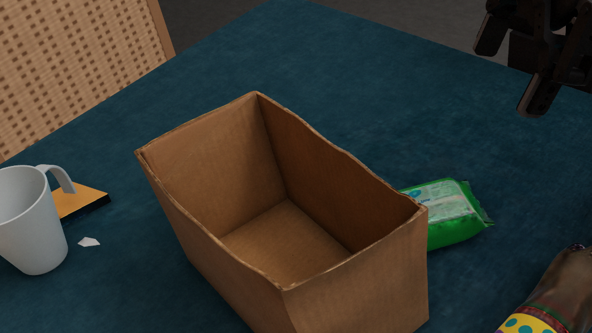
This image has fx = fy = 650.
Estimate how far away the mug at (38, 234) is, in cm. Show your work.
Actual span ≈ 11.9 cm
Endpoints: (38, 164), (38, 274)
Span in pixels = 274 − 164 = 110 px
Depth = focal length × actual span ÷ span in pixels = 650 × 11.9 ÷ 110 = 70.3 cm
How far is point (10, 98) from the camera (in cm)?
124.9
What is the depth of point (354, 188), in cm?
60.4
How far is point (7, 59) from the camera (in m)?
1.22
